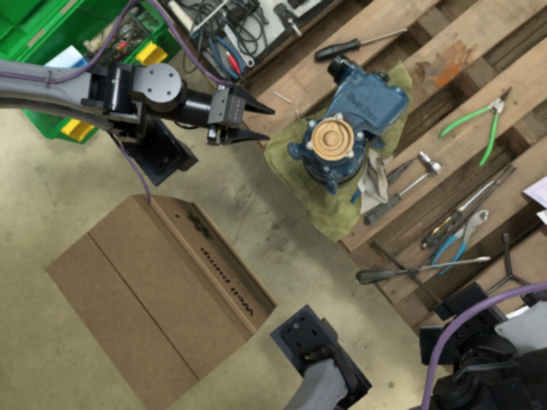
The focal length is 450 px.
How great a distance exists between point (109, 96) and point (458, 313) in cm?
58.2

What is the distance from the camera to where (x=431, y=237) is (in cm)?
90.8

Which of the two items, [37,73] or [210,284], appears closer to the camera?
[37,73]

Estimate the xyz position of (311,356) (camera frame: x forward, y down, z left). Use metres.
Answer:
(0.807, 0.273, -0.068)

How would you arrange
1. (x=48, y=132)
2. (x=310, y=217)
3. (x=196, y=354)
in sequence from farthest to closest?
1. (x=48, y=132)
2. (x=310, y=217)
3. (x=196, y=354)

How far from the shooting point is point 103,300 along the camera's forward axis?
35.48 inches

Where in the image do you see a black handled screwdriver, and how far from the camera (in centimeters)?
(350, 45), 96.4 centimeters

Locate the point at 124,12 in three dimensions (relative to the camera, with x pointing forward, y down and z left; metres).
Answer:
(0.652, -0.280, 0.217)

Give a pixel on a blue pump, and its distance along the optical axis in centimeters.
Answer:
[362,102], 77.9 centimeters

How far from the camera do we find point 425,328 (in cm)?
91.7

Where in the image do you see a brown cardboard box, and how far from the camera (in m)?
[162,293], 0.887 m

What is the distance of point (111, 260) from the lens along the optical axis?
90.5cm

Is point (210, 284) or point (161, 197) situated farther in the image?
point (161, 197)

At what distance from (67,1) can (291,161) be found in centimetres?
77.4

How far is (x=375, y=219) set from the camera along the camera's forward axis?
0.937m

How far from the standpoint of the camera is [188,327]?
2.872ft

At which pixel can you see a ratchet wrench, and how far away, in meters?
[396, 197], 0.931 meters

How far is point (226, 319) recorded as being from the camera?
867 millimetres

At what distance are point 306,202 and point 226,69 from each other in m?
0.343

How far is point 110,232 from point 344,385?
53.6 centimetres

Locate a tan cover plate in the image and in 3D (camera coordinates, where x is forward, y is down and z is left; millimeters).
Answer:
(331, 133), at (786, -125, -101)

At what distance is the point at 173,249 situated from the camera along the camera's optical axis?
0.890 meters
